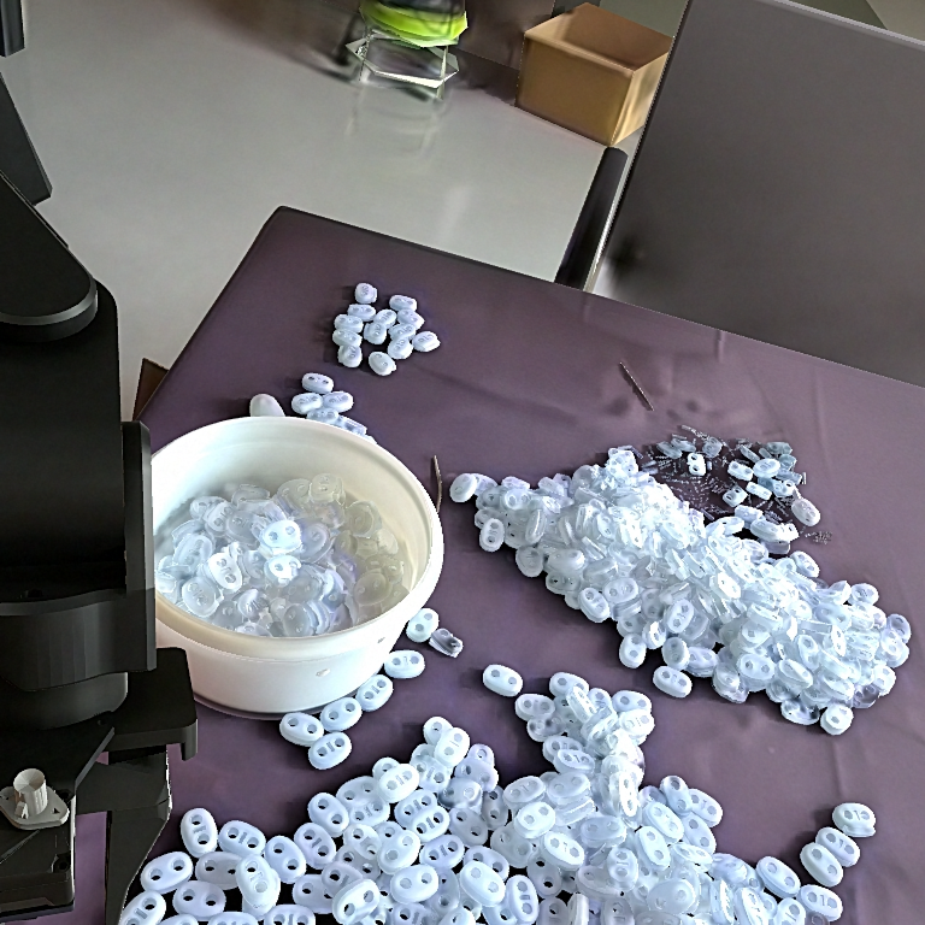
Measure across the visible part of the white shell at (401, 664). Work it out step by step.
Real size ~ 2.2 cm
Endpoints: (384, 664), (423, 664)
Size in the image = 423 - 384 = 39 px
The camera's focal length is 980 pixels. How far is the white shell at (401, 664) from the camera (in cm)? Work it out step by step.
Distance = focal length * real size / size in the image = 980 * 2.2 / 39 = 55.3 cm
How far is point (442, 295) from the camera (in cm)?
84.3
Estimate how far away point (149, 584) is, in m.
0.325
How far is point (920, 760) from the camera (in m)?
0.578
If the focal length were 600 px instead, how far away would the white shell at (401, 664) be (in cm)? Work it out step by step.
Distance = focal length * real size / size in the image = 600 * 2.2 / 39 = 33.8 cm
